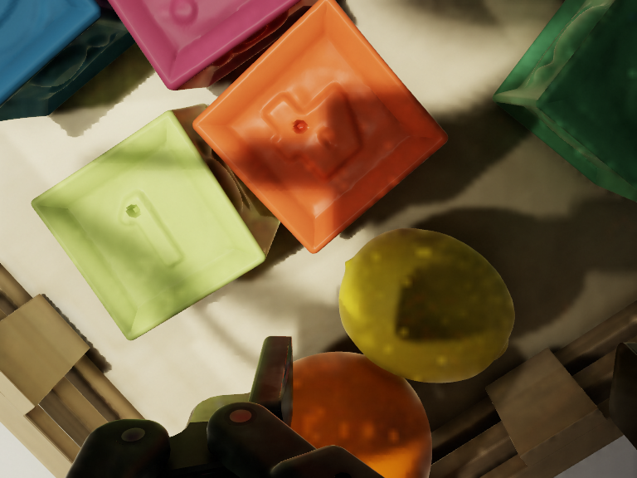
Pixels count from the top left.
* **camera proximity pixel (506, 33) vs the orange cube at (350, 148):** The orange cube at (350, 148)
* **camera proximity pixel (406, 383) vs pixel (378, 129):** Pixel (378, 129)
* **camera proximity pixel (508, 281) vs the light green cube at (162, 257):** The light green cube at (162, 257)
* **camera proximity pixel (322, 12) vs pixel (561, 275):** Pixel (322, 12)
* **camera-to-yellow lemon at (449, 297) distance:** 19.1 cm
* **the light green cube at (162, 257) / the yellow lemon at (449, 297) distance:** 9.1 cm
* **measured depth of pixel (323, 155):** 18.1 cm
